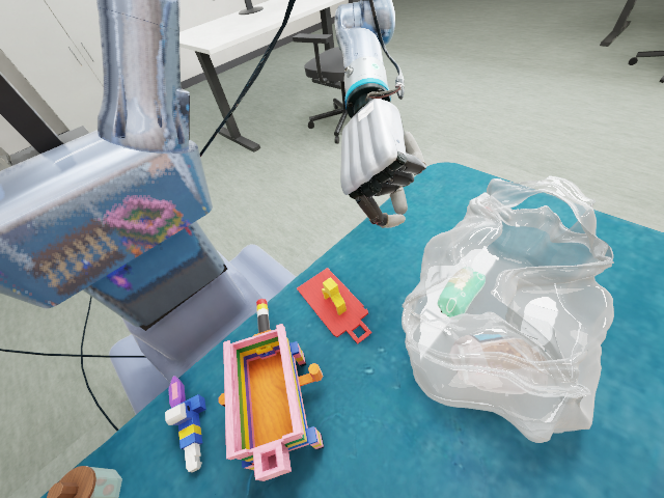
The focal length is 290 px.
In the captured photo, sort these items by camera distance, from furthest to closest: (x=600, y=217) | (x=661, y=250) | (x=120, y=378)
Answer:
1. (x=120, y=378)
2. (x=600, y=217)
3. (x=661, y=250)

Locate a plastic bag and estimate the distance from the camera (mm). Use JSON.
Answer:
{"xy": [542, 298], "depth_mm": 408}

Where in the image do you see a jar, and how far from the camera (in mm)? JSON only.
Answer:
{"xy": [110, 481], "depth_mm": 376}

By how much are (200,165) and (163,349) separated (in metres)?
0.405

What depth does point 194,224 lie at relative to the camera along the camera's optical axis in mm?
506

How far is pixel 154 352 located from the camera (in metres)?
0.655

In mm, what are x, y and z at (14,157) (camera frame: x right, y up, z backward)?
(-439, 127, -406)

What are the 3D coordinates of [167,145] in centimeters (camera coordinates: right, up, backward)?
(-21.5, 13.5, -38.6)

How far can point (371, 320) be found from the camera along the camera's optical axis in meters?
0.494

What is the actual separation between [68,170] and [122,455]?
1.273 ft

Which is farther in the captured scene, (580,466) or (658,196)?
(658,196)

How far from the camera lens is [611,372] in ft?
1.303

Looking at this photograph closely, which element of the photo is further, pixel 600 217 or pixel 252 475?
pixel 600 217

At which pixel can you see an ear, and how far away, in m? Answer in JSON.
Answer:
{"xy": [174, 390], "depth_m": 0.448}

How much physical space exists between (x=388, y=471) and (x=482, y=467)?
0.369ft

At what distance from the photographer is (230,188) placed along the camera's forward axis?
2085 millimetres

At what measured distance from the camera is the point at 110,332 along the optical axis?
143.8 centimetres

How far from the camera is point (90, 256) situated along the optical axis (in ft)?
1.251

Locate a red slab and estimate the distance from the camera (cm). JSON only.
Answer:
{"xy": [336, 296], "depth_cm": 48.2}

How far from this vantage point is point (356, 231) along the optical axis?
2.064 feet

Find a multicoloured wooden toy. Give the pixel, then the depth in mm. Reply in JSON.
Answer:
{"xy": [252, 383], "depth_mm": 413}

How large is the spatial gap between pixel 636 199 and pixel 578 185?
0.254m
